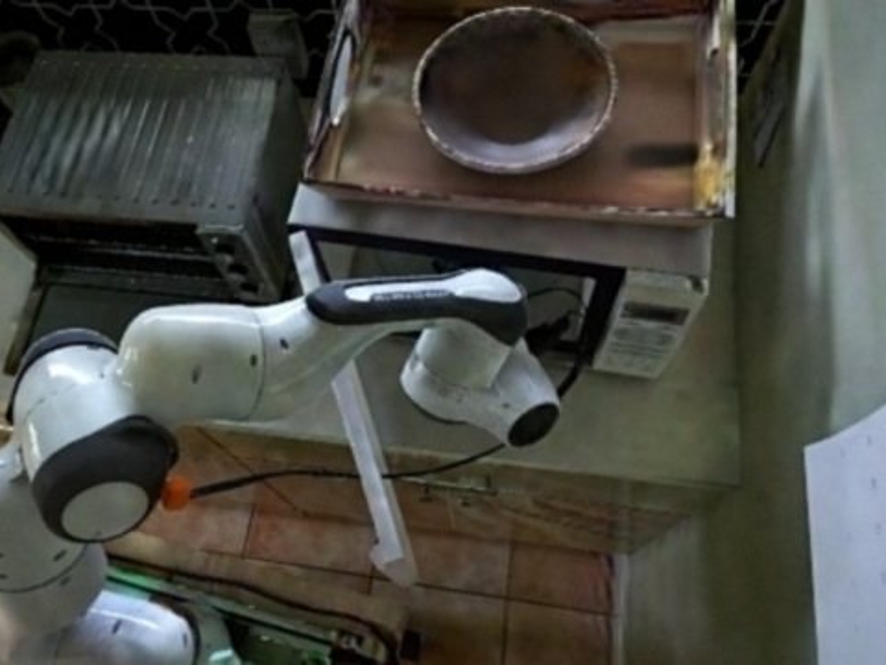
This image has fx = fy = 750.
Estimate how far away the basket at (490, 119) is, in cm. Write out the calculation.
Actual size ≈ 25.1 cm
Opposite edges: (411, 90), (617, 90)
Size in pixels = 617 - 411 = 206 px
Depth = focal length × actual size / size in pixels = 750 × 25.1 / 206 = 91.4 cm
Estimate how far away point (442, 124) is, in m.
0.952
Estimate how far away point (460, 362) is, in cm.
80.5
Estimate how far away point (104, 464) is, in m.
0.598
